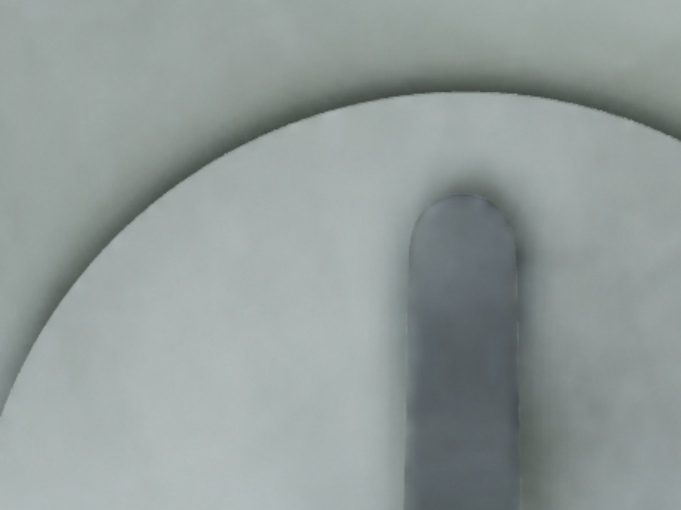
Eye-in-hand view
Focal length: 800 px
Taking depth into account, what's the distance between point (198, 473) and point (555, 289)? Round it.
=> 8cm
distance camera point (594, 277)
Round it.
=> 16cm
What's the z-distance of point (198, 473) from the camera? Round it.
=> 18cm
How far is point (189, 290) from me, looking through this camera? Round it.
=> 17cm
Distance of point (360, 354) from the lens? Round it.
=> 17cm
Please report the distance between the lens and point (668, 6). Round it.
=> 16cm
